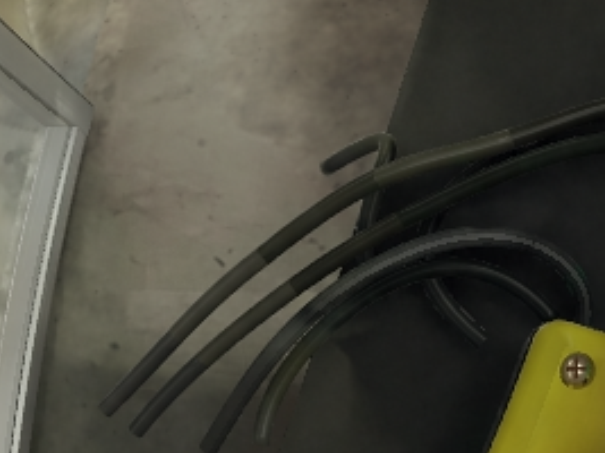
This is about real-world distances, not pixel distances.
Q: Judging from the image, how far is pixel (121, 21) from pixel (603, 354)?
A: About 138.6 cm apart.
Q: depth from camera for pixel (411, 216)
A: Maybe 18.7 cm.
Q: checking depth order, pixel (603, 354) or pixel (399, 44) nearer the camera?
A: Pixel (603, 354) is the nearer one.
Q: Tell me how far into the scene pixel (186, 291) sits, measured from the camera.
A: 116.1 cm.
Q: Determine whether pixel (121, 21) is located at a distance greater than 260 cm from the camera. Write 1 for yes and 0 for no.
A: 0
